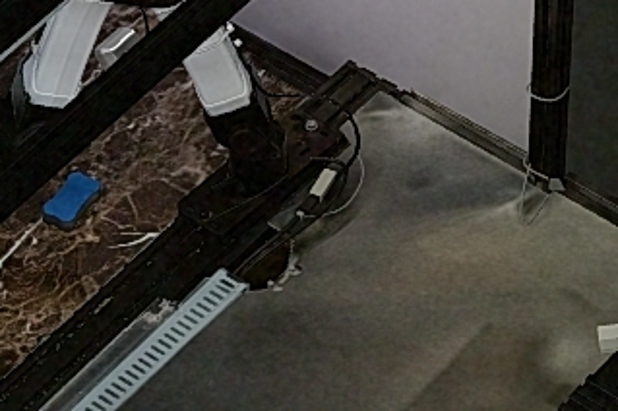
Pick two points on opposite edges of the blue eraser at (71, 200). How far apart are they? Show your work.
Actual span ≈ 7.1 cm
Edge pixels: (52, 224), (90, 178)
Span in pixels = sqrt((90 - 52)^2 + (224 - 178)^2) = 60 px
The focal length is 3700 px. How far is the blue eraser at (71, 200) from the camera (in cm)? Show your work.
Depth = focal length * actual span / span in pixels = 3700 * 7.1 / 60 = 437.8 cm
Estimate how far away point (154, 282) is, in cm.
408.8
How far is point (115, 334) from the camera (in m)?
4.039
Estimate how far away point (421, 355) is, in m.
3.983
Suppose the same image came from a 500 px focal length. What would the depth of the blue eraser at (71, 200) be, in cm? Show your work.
Depth = focal length * actual span / span in pixels = 500 * 7.1 / 60 = 59.2 cm
